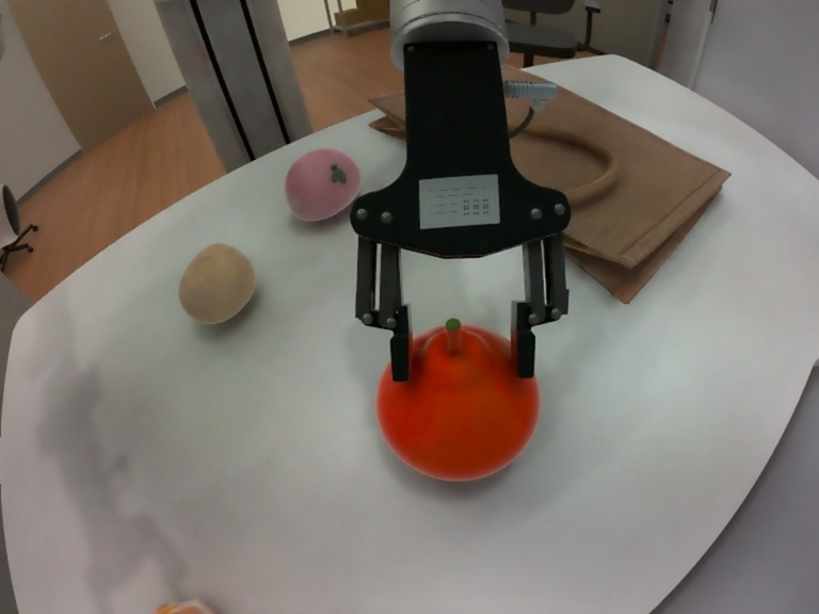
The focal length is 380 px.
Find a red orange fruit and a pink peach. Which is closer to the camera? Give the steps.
Red orange fruit: pixel (453, 368), depth: about 15.1 cm
Pink peach: pixel (325, 172), depth: about 29.3 cm
Comparison: 15.1 < 29.3
Answer: red orange fruit
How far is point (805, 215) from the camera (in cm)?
29.5
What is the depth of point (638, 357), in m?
0.230
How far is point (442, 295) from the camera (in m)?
0.277
